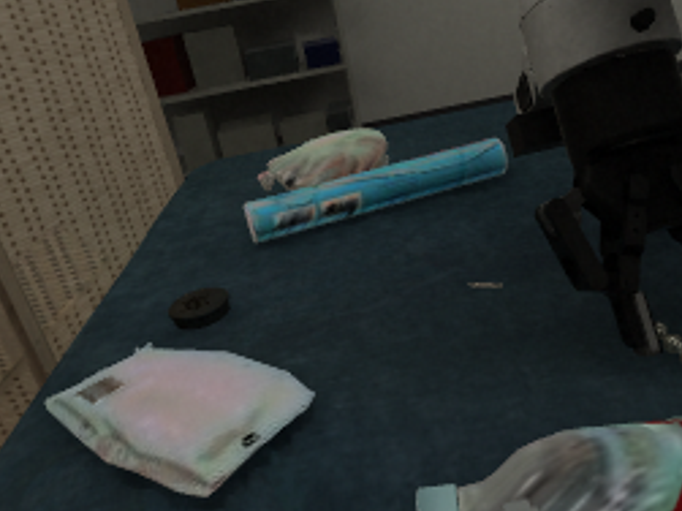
**Question:** Estimate how far from the lens the dark round disc at pixel (x=213, y=305) is. I need it in millimeters.
**Answer:** The dark round disc at pixel (x=213, y=305) sits 542 millimeters from the camera.

**Question:** Which of the white plastic packet at pixel (x=148, y=392) and the light blue roll at pixel (x=267, y=218) is at the front, depth-wise?
**Answer:** In the comparison between the white plastic packet at pixel (x=148, y=392) and the light blue roll at pixel (x=267, y=218), the closer to the camera is the white plastic packet.

**Question:** The surface at (x=547, y=468) is how far from the camera? I need it in millimeters.
**Answer:** The distance between the lens and the surface at (x=547, y=468) is 245 millimeters.

**Question:** Need depth of the surface at (x=588, y=490) from the camera. I need it in millimeters.
**Answer:** The scene depth at the surface at (x=588, y=490) is 232 millimeters.

**Question:** What's the distance from my viewpoint to the surface at (x=153, y=387)? I need it in millimeters.
**Answer:** The camera's distance to the surface at (x=153, y=387) comes out to 417 millimeters.

